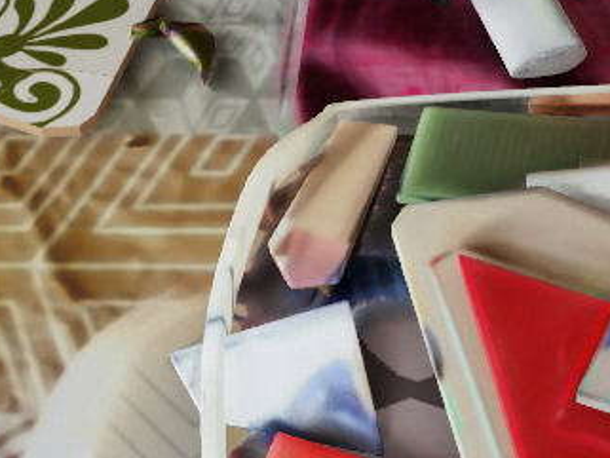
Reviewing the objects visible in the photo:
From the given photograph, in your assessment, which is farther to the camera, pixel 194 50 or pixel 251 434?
pixel 194 50

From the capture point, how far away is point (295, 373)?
528 millimetres

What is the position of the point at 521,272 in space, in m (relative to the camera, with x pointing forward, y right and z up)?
(0.523, 0.054, -0.011)

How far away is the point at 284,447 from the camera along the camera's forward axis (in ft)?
1.675

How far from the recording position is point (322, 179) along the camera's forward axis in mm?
560

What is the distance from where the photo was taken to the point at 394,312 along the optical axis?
0.544 metres

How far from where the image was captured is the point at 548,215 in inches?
21.03

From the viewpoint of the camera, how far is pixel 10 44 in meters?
0.673

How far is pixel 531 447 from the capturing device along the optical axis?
1.591 feet

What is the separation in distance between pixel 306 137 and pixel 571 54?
0.376ft

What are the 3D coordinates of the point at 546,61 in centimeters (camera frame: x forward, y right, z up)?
(64.8, 7.5, 5.2)

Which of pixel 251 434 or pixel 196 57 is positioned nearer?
pixel 251 434

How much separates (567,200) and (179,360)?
0.354ft

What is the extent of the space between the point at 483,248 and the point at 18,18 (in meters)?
0.220

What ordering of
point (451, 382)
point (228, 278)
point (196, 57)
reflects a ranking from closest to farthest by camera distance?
point (451, 382)
point (228, 278)
point (196, 57)

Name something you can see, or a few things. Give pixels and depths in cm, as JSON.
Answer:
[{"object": "white cylinder", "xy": [514, 12], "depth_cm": 65.9}, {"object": "red tile scrap", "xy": [552, 356], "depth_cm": 50.1}, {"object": "cream tile scrap", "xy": [607, 251], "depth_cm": 52.6}]

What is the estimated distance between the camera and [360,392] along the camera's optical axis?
20.62 inches

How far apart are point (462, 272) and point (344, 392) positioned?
0.042 m
